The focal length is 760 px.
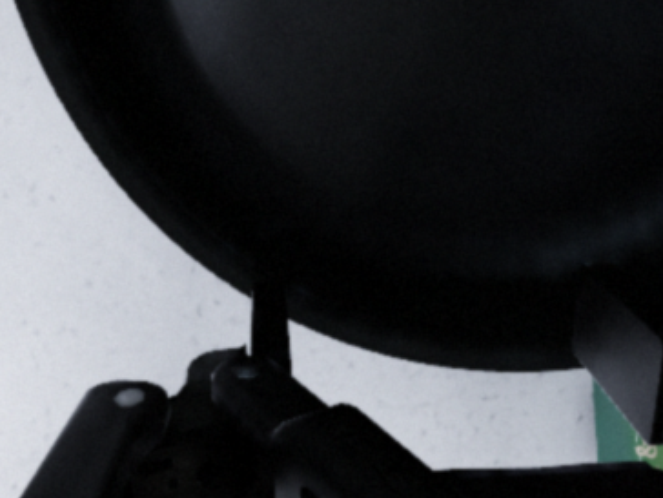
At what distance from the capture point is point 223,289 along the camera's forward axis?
0.269 m

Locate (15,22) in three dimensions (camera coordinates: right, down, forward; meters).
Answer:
(-0.104, -0.074, 0.244)

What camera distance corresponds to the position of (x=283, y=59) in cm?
25.1

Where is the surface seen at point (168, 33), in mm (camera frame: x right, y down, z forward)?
(-54, -70, 246)

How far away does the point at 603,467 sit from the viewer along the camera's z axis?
0.103m

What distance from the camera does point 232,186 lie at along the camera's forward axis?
250 millimetres

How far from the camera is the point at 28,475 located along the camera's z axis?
279 mm

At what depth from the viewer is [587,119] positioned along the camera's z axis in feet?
0.865

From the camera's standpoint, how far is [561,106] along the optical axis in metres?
0.262

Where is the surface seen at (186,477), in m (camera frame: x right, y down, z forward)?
(-0.023, 0.035, 0.115)

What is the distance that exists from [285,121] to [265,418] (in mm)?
163

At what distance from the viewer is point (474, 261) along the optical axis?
267 mm

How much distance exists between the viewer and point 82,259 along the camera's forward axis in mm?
263
